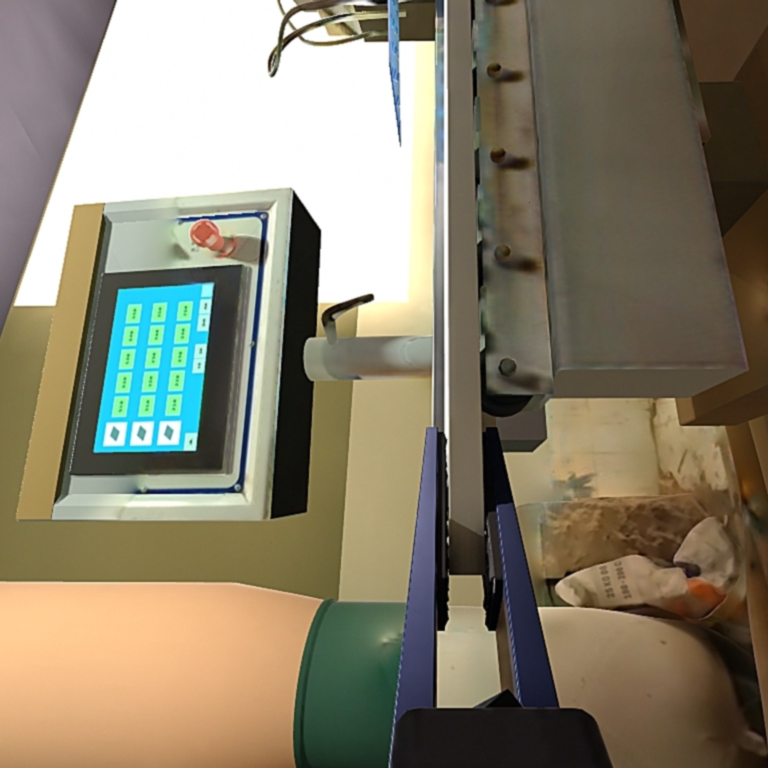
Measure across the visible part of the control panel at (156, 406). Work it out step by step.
Actual size ≈ 44.2 cm
Edge pixels: (149, 199), (161, 520)
Size in the image = √((161 - 149)² + (520 - 199)²) = 321 px
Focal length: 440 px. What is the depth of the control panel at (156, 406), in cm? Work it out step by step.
Depth = focal length × actual size / size in the image = 440 × 44.2 / 321 = 60.6 cm
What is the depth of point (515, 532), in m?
0.109
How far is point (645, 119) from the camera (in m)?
0.189
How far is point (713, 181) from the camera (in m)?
0.460
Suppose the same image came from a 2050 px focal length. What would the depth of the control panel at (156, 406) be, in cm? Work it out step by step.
Depth = focal length × actual size / size in the image = 2050 × 44.2 / 321 = 282.3 cm
